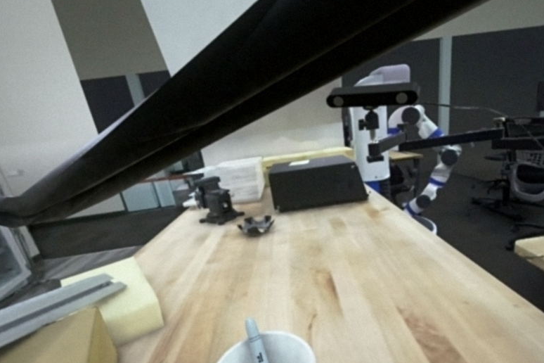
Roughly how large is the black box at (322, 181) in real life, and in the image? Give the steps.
Physical size ≈ 32.3 cm
Opposite edges: (270, 189), (361, 176)
Apparent size = √((361 - 270)² + (189 - 176)²) = 92 px
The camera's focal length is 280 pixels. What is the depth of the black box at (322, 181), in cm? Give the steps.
Depth = focal length × physical size / apparent size = 280 × 32.3 / 92 = 98.3 cm
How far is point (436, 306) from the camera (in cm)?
43.6
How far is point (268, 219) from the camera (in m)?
0.882
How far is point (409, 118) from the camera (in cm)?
175.3
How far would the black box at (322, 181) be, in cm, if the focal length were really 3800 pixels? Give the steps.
Depth = focal length × physical size / apparent size = 3800 × 32.3 / 92 = 1334.1 cm
